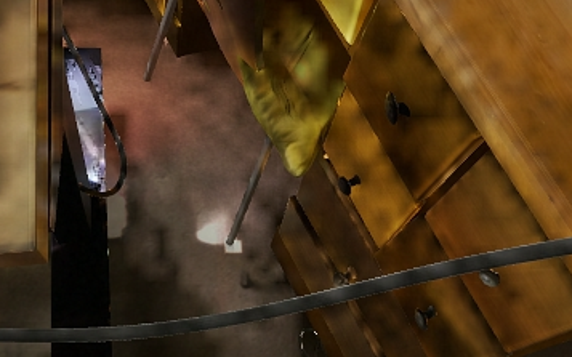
Say the depth of the wooden drawer at pixel (361, 352). Answer in cm.
~87.0 cm
Tell me how far into the scene point (426, 205) sits, measured from the camera. Answer in cm.
~59.8 cm
How far is point (569, 309) from me, looking through this camera? Answer in cm.
~41.5 cm
